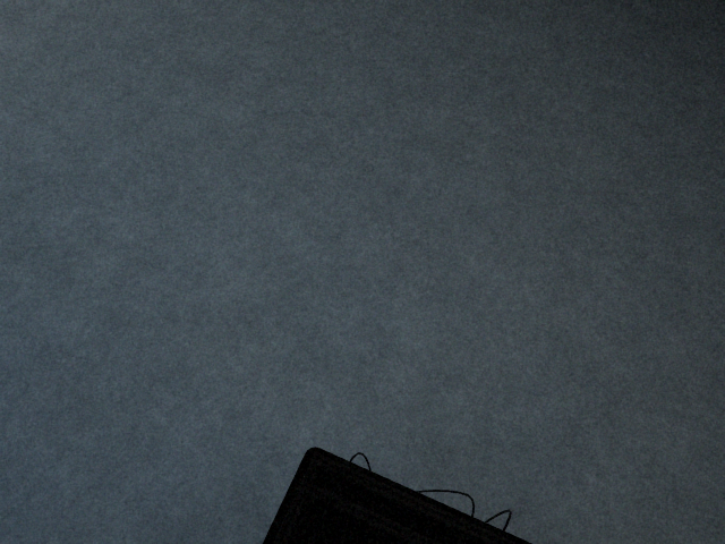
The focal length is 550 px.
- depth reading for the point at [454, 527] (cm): 97.5
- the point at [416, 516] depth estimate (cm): 101.8
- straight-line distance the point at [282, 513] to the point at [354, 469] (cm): 15.2
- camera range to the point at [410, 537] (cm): 96.1
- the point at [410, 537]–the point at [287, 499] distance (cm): 23.7
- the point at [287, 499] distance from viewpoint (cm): 102.0
